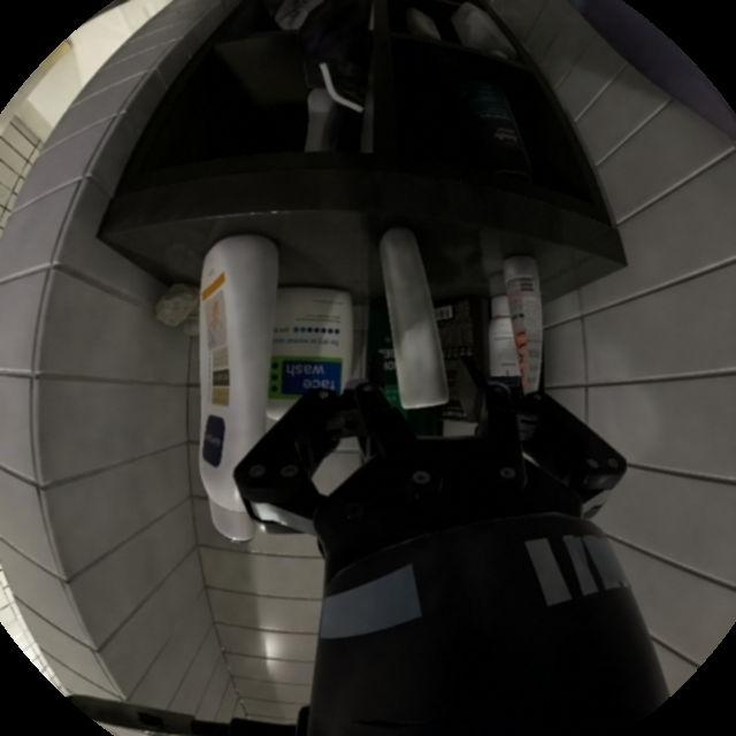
Measured along the approach axis, the fingertips are short of the dark cloth at pixel (x=337, y=63) by 7.6 inches.
Relative to where the gripper currently aims, the dark cloth at pixel (x=337, y=63) lies 2.7 inches left and 11.1 inches up.
The axial distance from the jaws to the dark bottle at pixel (x=488, y=140) is 6.7 inches.
The arm brings its fingertips to the white container at pixel (x=403, y=270) by translating the gripper 0.4 inches left, 2.1 inches up and 1.1 inches forward.
The lateral shift required before the jaws line up with the dark bottle at pixel (x=488, y=140) is 3.6 inches right.
Aligning the TCP with the white tube at pixel (x=528, y=293) requires a shift to the right.
Checking the surface at (x=321, y=351) against the surface at (x=206, y=202), the one nearer my gripper is the surface at (x=321, y=351).
